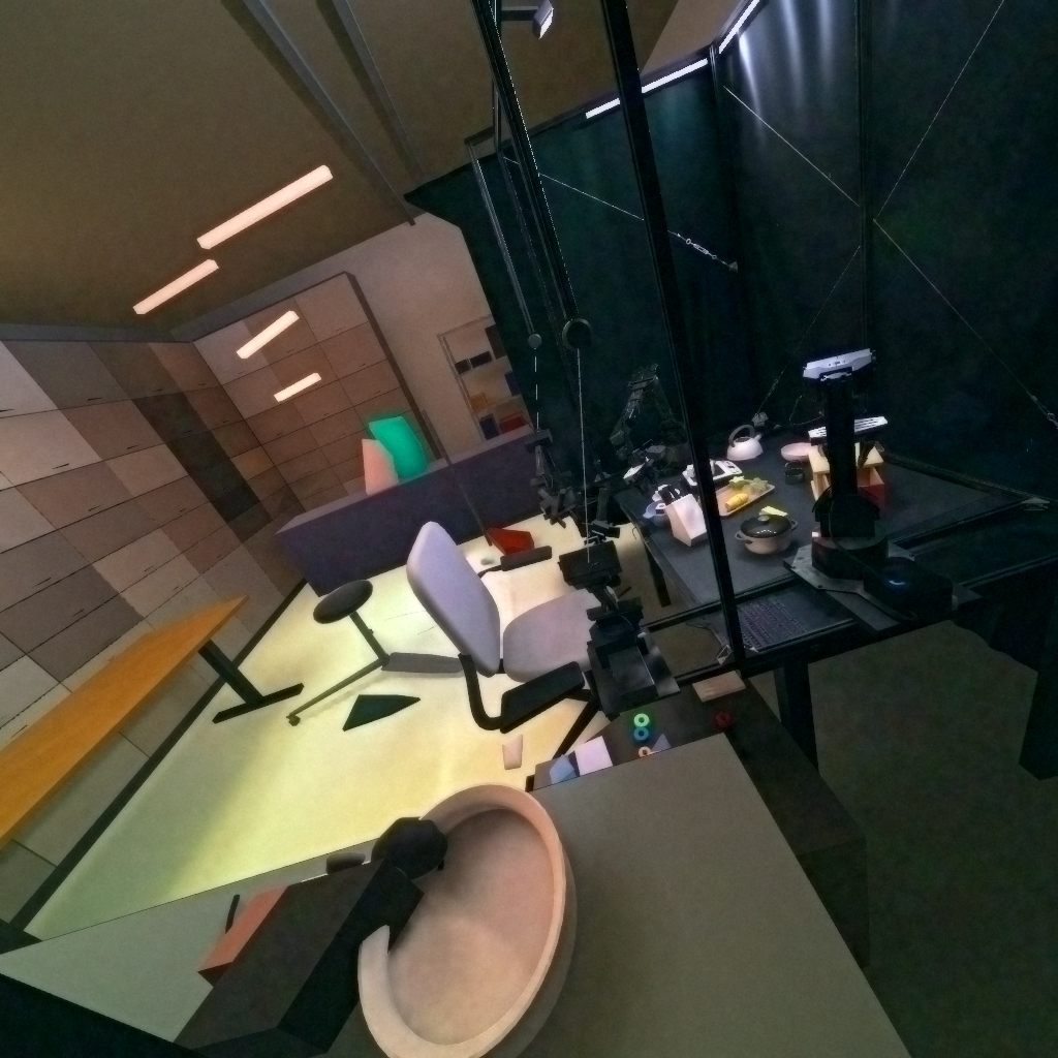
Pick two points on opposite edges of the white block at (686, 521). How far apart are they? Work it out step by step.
Real size ≈ 14.0 cm
Opposite edges: (676, 501), (697, 543)
Size in the image = √((697 - 676)² + (543 - 501)²) = 47 px
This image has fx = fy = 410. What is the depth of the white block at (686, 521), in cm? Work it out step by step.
Depth = focal length × real size / size in the image = 410 × 14.0 / 47 = 122.1 cm
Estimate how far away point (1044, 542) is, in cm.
80.5
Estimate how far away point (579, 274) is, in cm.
156.3
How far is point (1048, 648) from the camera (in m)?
0.926
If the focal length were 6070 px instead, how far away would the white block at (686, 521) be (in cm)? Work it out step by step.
Depth = focal length × real size / size in the image = 6070 × 14.0 / 47 = 1808.1 cm
